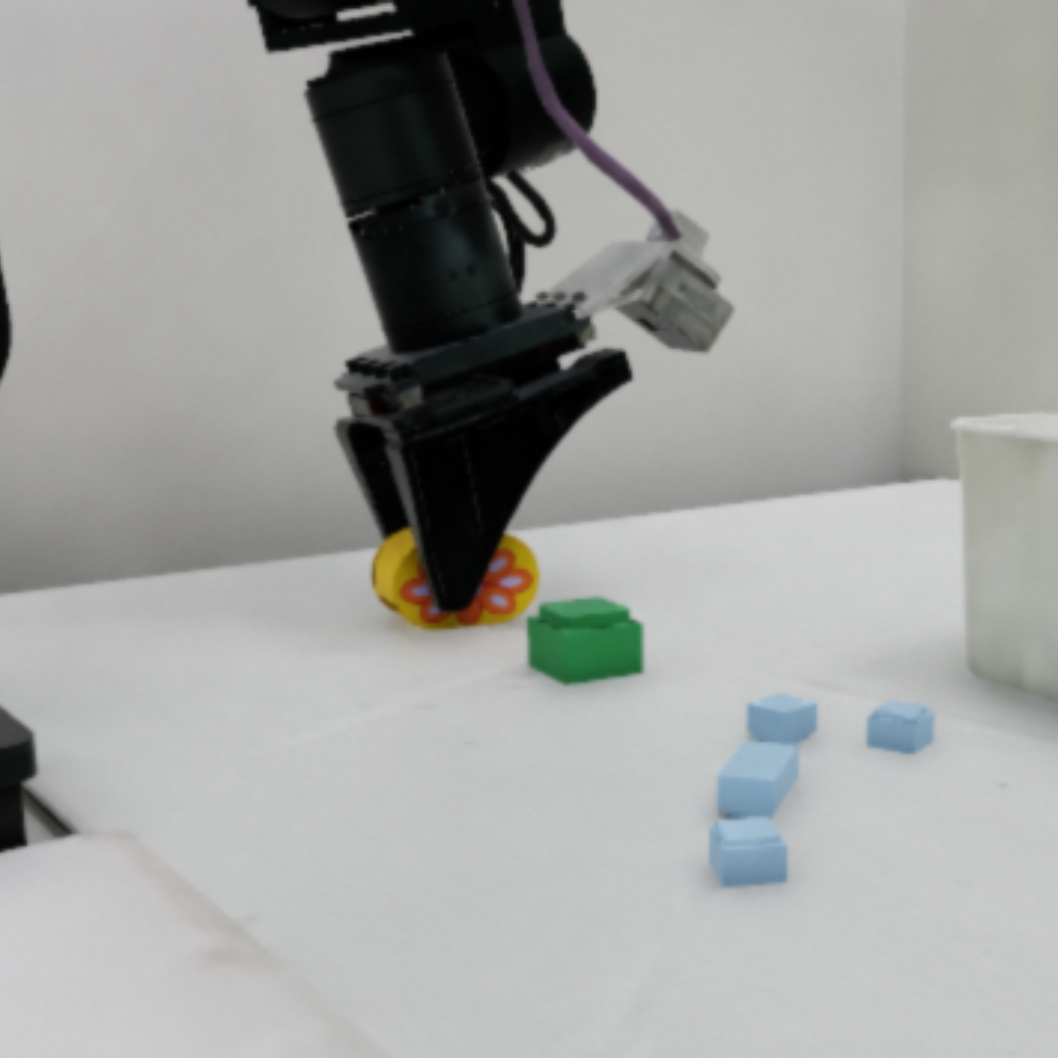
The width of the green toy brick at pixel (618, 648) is 43 mm.
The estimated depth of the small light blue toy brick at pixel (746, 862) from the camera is 348 mm.
